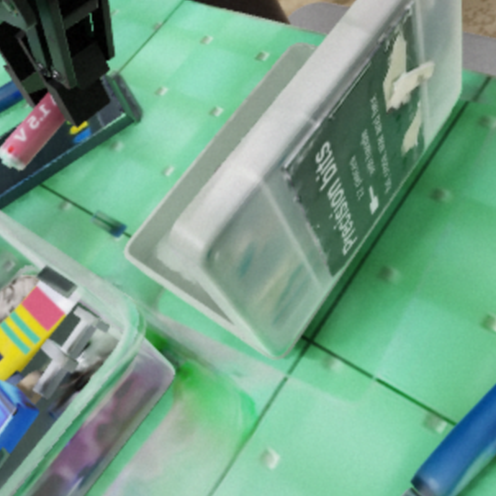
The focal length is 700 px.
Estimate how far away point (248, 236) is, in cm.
17.2
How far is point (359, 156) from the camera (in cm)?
20.4
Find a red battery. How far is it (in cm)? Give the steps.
Pixel: (36, 125)
Edges: (5, 165), (57, 106)
Span in pixels = √((57 - 5)² + (165 - 106)²) = 79 px
True span ≈ 2.6 cm
Distance from the camera = focal length × true span / span in pixels = 700 × 2.6 / 79 = 23.0 cm
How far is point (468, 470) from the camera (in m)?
0.191
